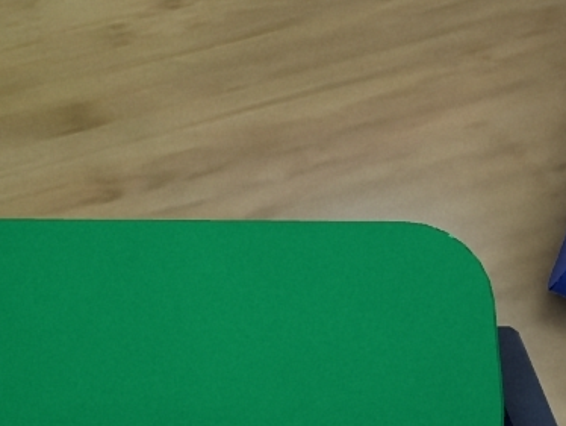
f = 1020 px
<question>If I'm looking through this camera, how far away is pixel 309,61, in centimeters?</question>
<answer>I'd estimate 30.2 centimeters.</answer>
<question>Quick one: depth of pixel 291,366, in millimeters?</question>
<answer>Maybe 97 millimeters.</answer>
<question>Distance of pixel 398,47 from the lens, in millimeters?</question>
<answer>Looks like 306 millimeters.</answer>
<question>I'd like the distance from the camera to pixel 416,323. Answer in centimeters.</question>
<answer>I'd say 10.0 centimeters.</answer>
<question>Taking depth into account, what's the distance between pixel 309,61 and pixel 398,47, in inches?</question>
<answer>Estimated: 1.1 inches.</answer>
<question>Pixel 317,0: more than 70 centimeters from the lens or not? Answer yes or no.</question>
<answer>No</answer>
